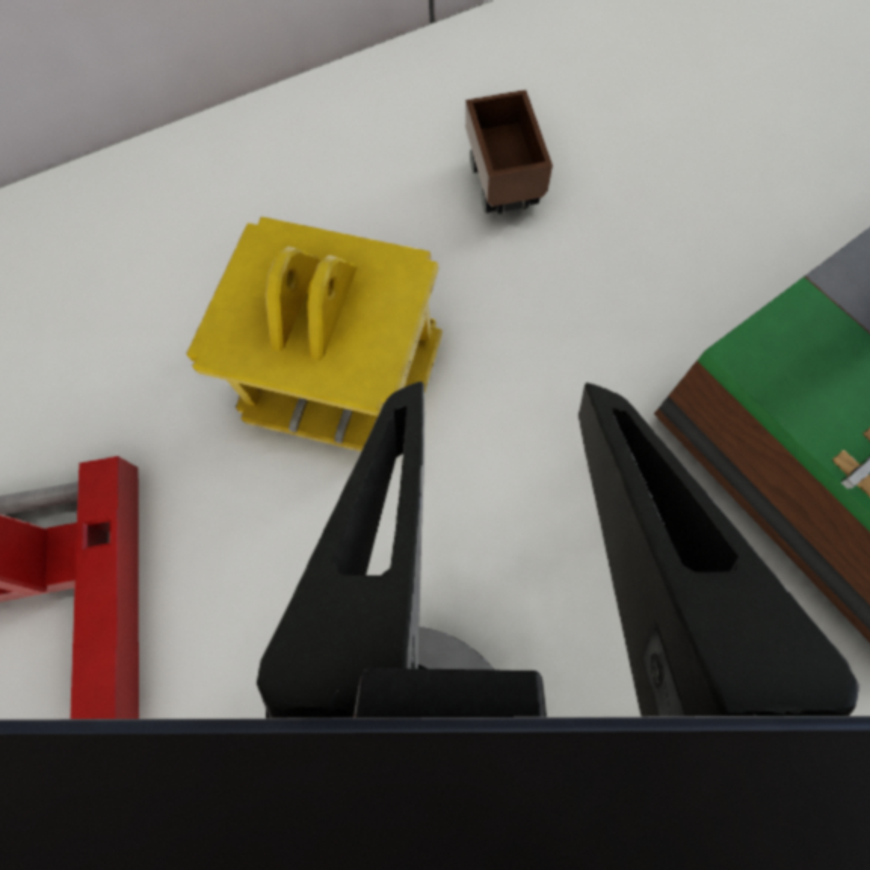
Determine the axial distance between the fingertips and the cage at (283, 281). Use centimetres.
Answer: 6.2cm
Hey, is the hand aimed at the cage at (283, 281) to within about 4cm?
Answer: no
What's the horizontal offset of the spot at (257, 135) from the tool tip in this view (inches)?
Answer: left: 4.0in
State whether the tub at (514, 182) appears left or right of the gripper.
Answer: right
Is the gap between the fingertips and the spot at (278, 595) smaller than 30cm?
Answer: yes
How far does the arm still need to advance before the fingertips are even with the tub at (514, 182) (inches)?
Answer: 5.7in
